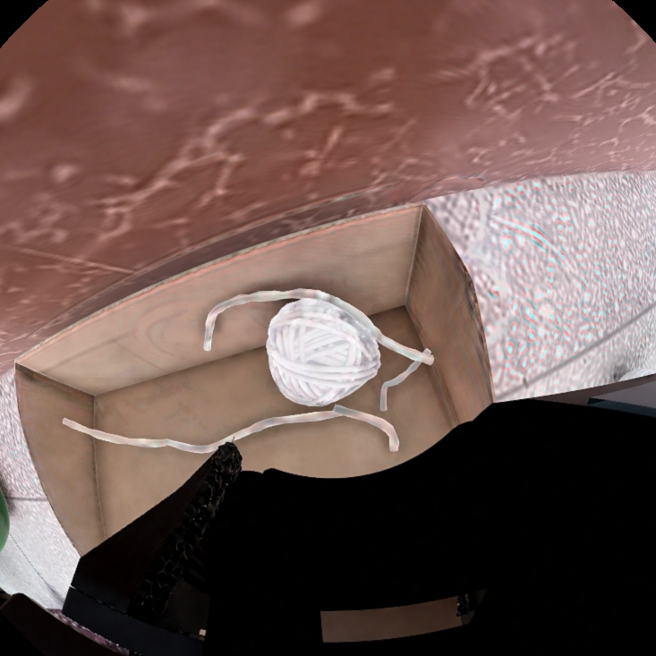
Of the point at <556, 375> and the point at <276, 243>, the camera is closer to the point at <276, 243>.
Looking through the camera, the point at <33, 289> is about 112 mm away.
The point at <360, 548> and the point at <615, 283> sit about 425 mm from each other.
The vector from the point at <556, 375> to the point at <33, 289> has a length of 441 mm.
